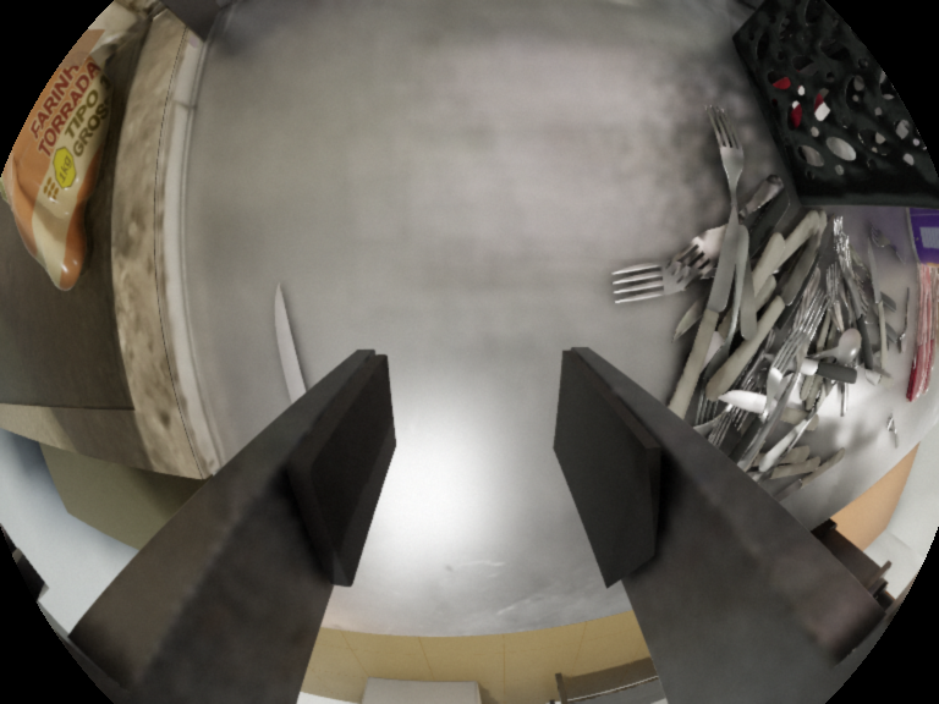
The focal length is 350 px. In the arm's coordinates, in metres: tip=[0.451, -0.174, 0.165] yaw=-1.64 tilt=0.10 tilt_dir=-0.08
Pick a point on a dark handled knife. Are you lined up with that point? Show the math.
Dark handled knife: pixel (836, 373)
Spot straight below the gripper: (469, 325)
Offset right in the image ≈ 0.360 m
Offset up in the image ≈ -0.038 m
Image right, in the arm's axes = (cos(yaw), sin(yaw)) = (cos(-1.64), sin(-1.64)) = (-0.069, -0.998)
Image up, in the arm's axes = (-sin(yaw), cos(yaw)) = (0.998, -0.069)
Move = offset right · image right + offset up · image up = 0.360 · (-0.069, -0.998) + (-0.038) · (0.998, -0.069) = (-0.063, -0.357) m
New position = tip + move = (0.451, -0.174) + (-0.063, -0.357) = (0.388, -0.531) m
Length of the move = √((-0.063)² + (-0.357)²) = 0.363 m
Lined up (within 0.02 m)? 0.363 ≥ 0.02, so no
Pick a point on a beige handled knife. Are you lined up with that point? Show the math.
Beige handled knife: pixel (687, 385)
Spot straight below the gripper: (469, 325)
Offset right in the image ≈ 0.155 m
Offset up in the image ≈ -0.041 m
Image right, in the arm's axes = (cos(yaw), sin(yaw)) = (cos(-1.64), sin(-1.64)) = (-0.069, -0.998)
Image up, in the arm's axes = (-sin(yaw), cos(yaw)) = (0.998, -0.069)
Move = offset right · image right + offset up · image up = 0.155 · (-0.069, -0.998) + (-0.041) · (0.998, -0.069) = (-0.052, -0.152) m
New position = tip + move = (0.451, -0.174) + (-0.052, -0.152) = (0.399, -0.326) m
Length of the move = √((-0.052)² + (-0.152)²) = 0.161 m
Lined up (within 0.02 m)? 0.161 ≥ 0.02, so no
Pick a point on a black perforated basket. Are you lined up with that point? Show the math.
Black perforated basket: pixel (799, 166)
Spot straight below the gripper: (469, 325)
Offset right in the image ≈ 0.289 m
Offset up in the image ≈ 0.146 m
Image right, in the arm's axes = (cos(yaw), sin(yaw)) = (cos(-1.64), sin(-1.64)) = (-0.069, -0.998)
Image up, in the arm's axes = (-sin(yaw), cos(yaw)) = (0.998, -0.069)
Move = offset right · image right + offset up · image up = 0.289 · (-0.069, -0.998) + 0.146 · (0.998, -0.069) = (0.126, -0.298) m
New position = tip + move = (0.451, -0.174) + (0.126, -0.298) = (0.577, -0.472) m
Length of the move = √(0.126² + (-0.298)²) = 0.324 m
Lined up (within 0.02 m)? 0.324 ≥ 0.02, so no
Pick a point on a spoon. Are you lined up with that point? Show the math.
Spoon: pixel (846, 345)
Spot straight below the gripper: (469, 325)
Offset right in the image ≈ 0.370 m
Offset up in the image ≈ -0.010 m
Image right, in the arm's axes = (cos(yaw), sin(yaw)) = (cos(-1.64), sin(-1.64)) = (-0.069, -0.998)
Image up, in the arm's axes = (-sin(yaw), cos(yaw)) = (0.998, -0.069)
Move = offset right · image right + offset up · image up = 0.370 · (-0.069, -0.998) + (-0.010) · (0.998, -0.069) = (-0.036, -0.369) m
New position = tip + move = (0.451, -0.174) + (-0.036, -0.369) = (0.415, -0.543) m
Length of the move = √((-0.036)² + (-0.369)²) = 0.371 m
Lined up (within 0.02 m)? 0.371 ≥ 0.02, so no
